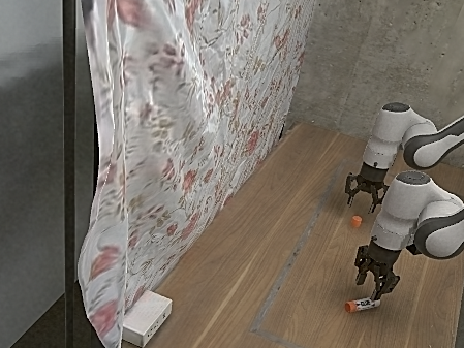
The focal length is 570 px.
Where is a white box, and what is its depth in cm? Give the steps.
Position in the image: (136, 325)
Edges: (131, 307), (158, 328)
Apparent size = √((158 − 131)² + (328 − 307)²) = 34 px
Real size ≈ 8.0 cm
Distance from the camera = focal length × real size ÷ apparent size = 570 × 8.0 ÷ 34 = 134.1 cm
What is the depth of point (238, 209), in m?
1.825
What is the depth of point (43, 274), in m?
2.458
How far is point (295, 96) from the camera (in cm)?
238.0
